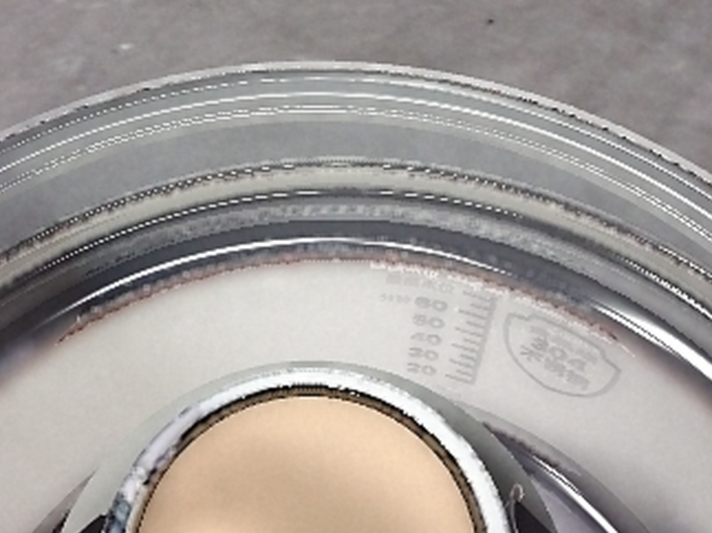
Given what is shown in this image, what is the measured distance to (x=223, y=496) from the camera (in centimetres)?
9.7

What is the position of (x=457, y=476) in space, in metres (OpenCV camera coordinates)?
(0.011, 0.023, 0.101)

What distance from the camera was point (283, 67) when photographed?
0.643 ft

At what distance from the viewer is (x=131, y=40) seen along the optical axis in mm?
424

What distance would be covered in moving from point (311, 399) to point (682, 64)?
0.362 meters

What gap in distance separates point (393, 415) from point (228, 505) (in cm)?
2.1

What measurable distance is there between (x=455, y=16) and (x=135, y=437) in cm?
34.4

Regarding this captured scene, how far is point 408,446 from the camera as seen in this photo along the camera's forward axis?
0.102m

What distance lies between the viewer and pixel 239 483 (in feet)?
0.321

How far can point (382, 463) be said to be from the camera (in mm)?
100

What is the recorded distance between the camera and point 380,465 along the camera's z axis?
10.0 centimetres

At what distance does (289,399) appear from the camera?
105 mm

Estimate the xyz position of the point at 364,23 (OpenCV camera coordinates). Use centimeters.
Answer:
(0.4, -11.4, 43.1)

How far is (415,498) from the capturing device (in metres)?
0.098

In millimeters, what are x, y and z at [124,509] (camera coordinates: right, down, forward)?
(-25, 26, 98)
